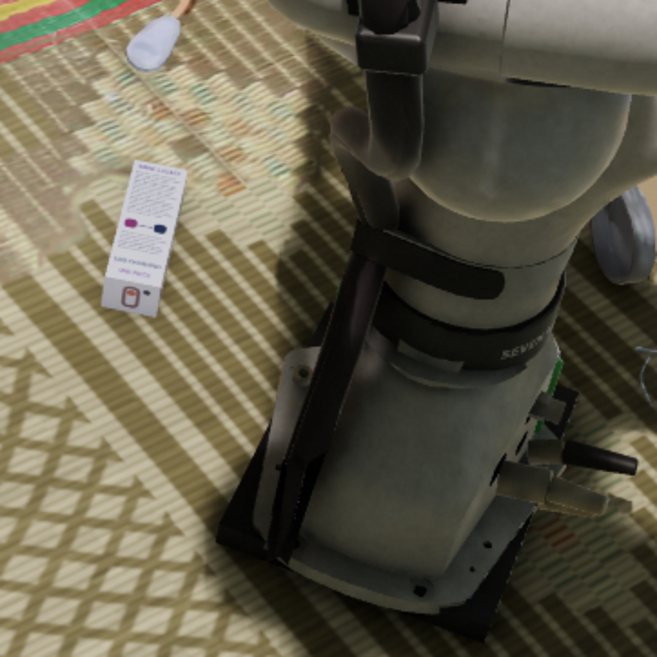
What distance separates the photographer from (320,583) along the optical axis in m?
1.487

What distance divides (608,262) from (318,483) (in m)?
0.345

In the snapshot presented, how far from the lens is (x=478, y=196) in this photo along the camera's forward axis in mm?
1083

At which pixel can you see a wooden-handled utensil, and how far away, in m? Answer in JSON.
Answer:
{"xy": [151, 58], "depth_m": 1.789}

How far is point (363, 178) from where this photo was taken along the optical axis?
1.358 meters

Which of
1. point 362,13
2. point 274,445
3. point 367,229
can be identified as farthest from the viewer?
point 274,445

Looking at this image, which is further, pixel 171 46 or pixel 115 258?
pixel 171 46

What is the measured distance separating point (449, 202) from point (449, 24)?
121 millimetres

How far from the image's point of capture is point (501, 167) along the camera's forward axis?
3.511 feet

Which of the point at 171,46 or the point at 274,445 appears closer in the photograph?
the point at 274,445

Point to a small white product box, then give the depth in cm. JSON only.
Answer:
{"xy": [160, 191], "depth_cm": 166.5}

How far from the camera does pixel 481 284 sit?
142.1 cm

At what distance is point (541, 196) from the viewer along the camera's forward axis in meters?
1.082

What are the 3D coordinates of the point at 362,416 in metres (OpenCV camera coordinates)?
(0.019, 0.051, 1.469)

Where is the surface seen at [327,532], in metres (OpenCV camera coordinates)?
(-0.001, 0.120, 1.489)

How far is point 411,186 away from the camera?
141.5 cm

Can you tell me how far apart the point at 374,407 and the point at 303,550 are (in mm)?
97

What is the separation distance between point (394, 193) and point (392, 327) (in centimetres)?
9.6

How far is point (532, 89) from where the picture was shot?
3.438ft
